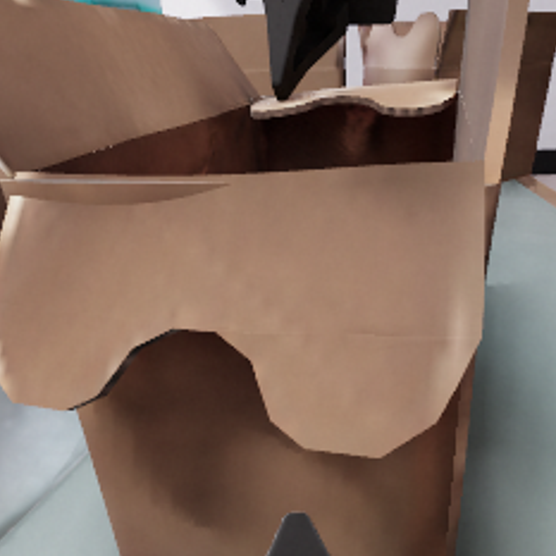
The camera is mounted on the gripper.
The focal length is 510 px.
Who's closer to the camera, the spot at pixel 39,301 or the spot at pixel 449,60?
The spot at pixel 39,301, by the look of it.
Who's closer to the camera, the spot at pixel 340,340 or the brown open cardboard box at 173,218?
The spot at pixel 340,340, by the look of it.
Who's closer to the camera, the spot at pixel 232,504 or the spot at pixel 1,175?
The spot at pixel 1,175, by the look of it.
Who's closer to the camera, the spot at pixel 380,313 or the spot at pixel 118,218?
The spot at pixel 380,313, by the look of it.
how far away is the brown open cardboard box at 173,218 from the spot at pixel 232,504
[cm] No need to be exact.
They're about 9 cm apart.
